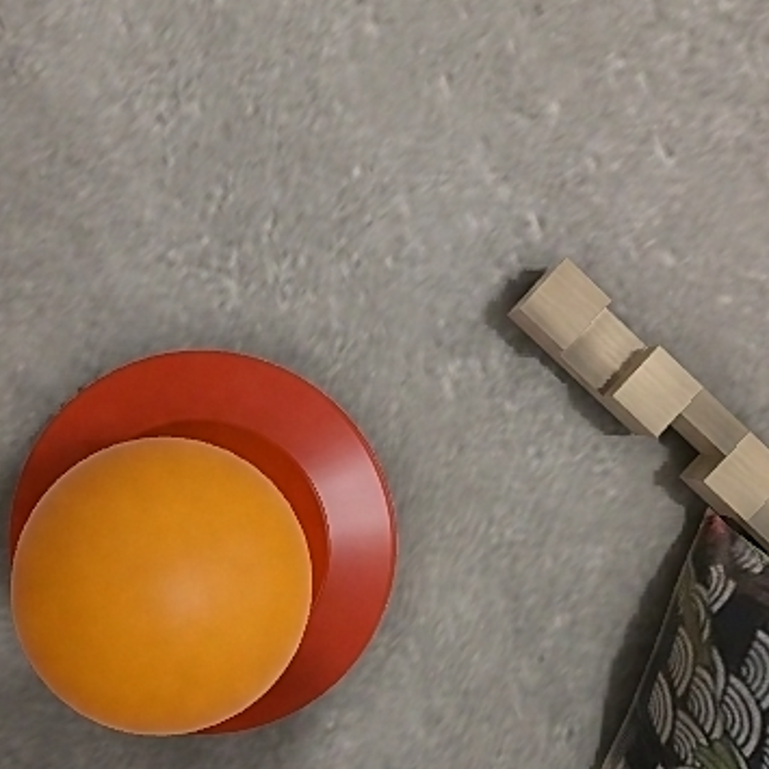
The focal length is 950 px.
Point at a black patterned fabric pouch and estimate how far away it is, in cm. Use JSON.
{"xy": [735, 648], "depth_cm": 15.8}
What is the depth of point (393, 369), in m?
0.18
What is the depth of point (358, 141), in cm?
17.3
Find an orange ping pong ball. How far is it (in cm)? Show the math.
Pixel: (165, 544)
Edges: (10, 585), (311, 585)
Apparent span = 311 - 10 = 301 px
Physical span ~ 3.9 cm
Distance = focal length * physical span / apparent span = 950 * 3.9 / 301 = 12.3 cm
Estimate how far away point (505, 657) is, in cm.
18.1
